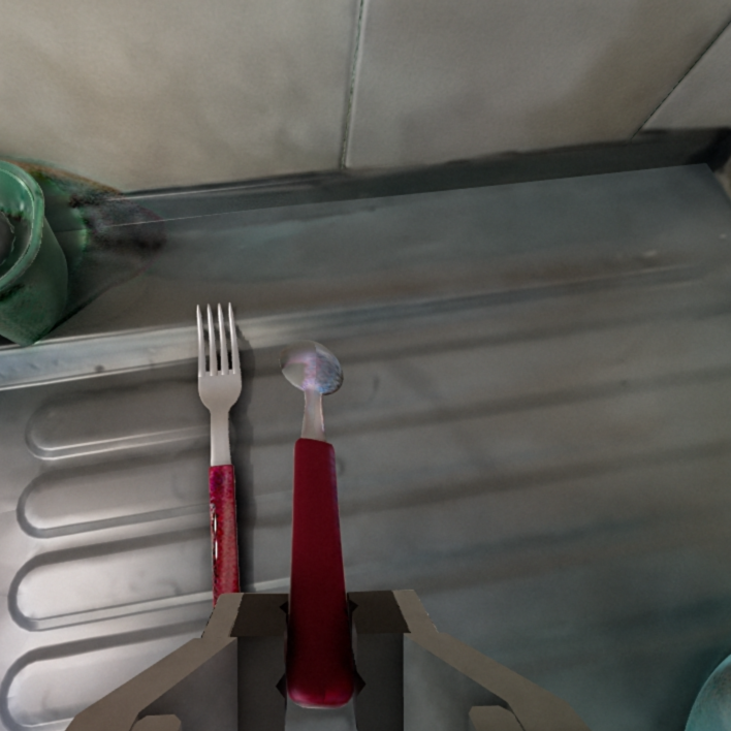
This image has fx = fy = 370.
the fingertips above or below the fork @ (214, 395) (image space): Below.
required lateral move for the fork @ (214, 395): Left.
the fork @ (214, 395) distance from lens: 213 millimetres.
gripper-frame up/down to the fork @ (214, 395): Up by 50 millimetres.
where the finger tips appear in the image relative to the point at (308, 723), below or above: Above.
